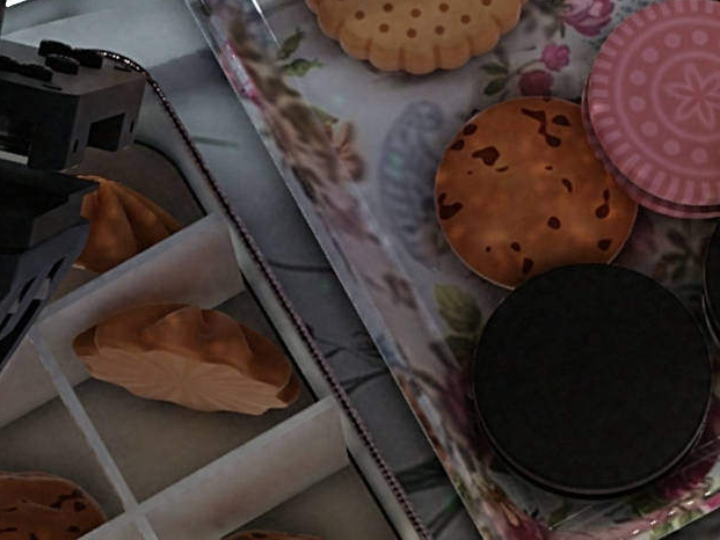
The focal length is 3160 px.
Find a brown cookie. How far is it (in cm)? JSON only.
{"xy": [545, 211], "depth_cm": 66.1}
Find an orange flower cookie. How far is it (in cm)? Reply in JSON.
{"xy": [222, 364], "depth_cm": 62.7}
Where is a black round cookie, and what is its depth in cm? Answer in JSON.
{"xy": [569, 401], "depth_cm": 64.7}
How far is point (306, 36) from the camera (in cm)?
69.2
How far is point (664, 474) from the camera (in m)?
0.649
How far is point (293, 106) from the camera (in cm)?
68.4
